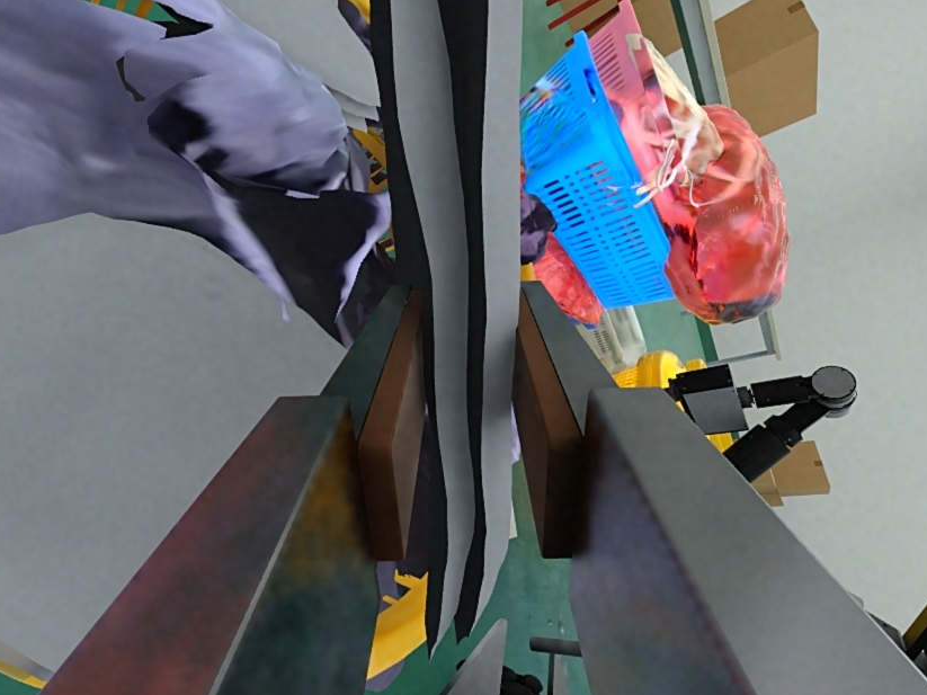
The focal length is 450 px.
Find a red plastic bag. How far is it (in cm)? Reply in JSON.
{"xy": [750, 255], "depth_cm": 73.4}
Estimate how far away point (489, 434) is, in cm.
6.6
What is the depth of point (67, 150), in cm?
16.0
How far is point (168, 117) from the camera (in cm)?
20.9
